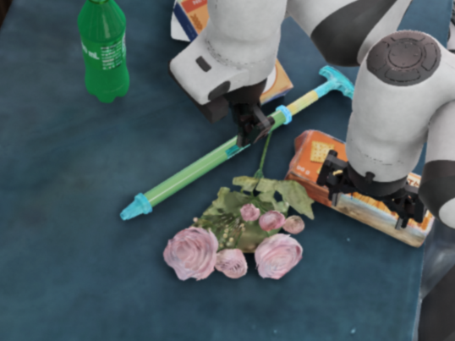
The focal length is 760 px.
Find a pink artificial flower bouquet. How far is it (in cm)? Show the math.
Pixel: (231, 230)
Edges: (218, 197), (292, 267)
Size in the image = √((292 − 218)² + (267 − 197)²) = 102 px
Actual size ≈ 14.8 cm
Distance = focal length × actual size ÷ size in the image = 760 × 14.8 ÷ 102 = 110.3 cm
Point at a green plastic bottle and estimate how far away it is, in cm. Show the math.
Pixel: (106, 47)
Edges: (82, 49), (124, 47)
Size in the image = √((124 − 82)² + (49 − 47)²) = 42 px
Actual size ≈ 6.0 cm
Distance = focal length × actual size ÷ size in the image = 760 × 6.0 ÷ 42 = 108.6 cm
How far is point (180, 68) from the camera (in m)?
0.897
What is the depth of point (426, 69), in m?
0.734
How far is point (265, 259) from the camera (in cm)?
103.6
